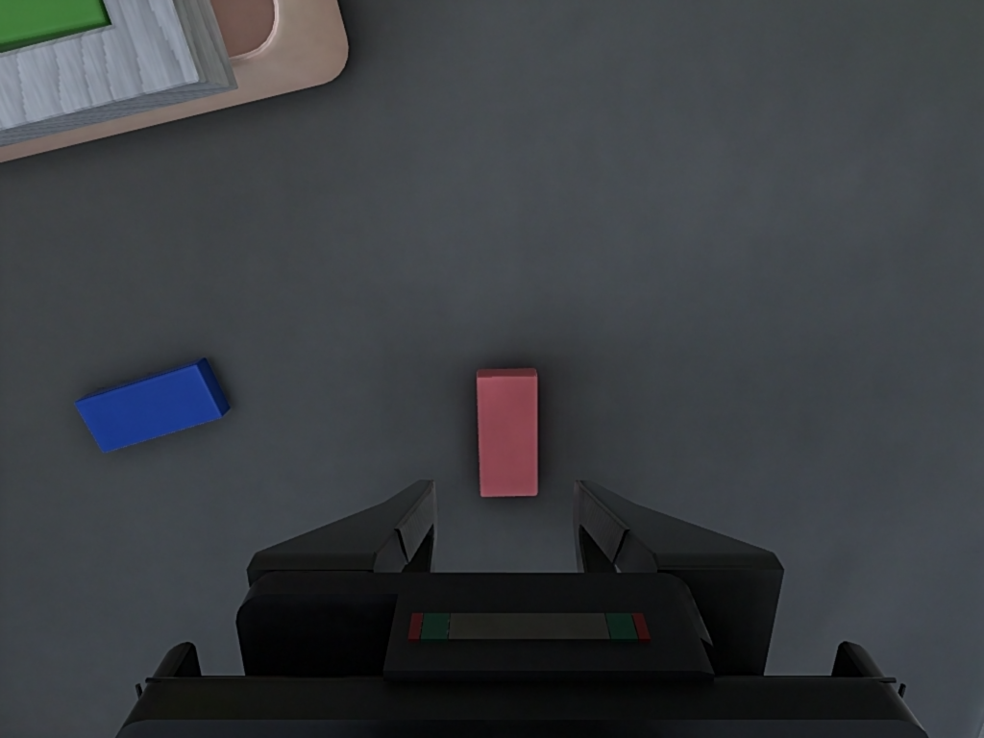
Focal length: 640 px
[request] Horizontally speaking, is the small blue block @ column 119, row 416 right of the tool tip? Answer yes or no.
[reply] no
[request] Left/right offset of the surface at column 39, row 731 with respect to the end effector?
[reply] 0.187 m to the left
[request] Advance the TCP 0.04 m along its approach direction: would it remain short of the small blue block @ column 119, row 416? Answer yes or no.
[reply] no
[request] Along the gripper's forward direction, how far do the fingertips have left to the small pink block @ column 503, row 413?
[reply] 0.028 m
[request] Tool tip moves 0.056 m along its heading. Still short of the surface at column 39, row 731 afterwards? Answer yes or no.
[reply] no
[request] How far are the gripper fingertips from the surface at column 598, row 110?
[reply] 0.113 m
